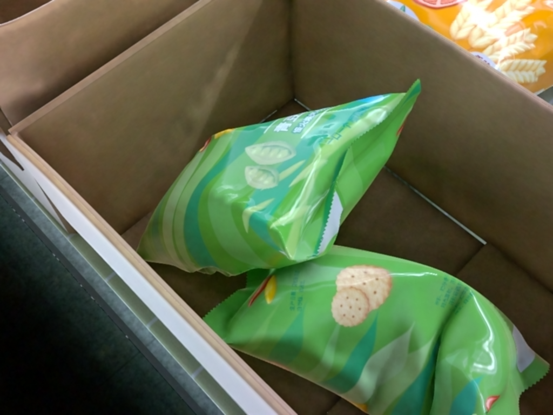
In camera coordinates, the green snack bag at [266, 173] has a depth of 28.7cm.
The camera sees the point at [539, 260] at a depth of 38.7cm.
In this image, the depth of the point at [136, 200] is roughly 41.3cm.
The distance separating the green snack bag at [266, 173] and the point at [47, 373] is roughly 90.0cm.
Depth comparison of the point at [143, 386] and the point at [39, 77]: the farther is the point at [143, 386].
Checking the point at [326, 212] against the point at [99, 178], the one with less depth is the point at [326, 212].
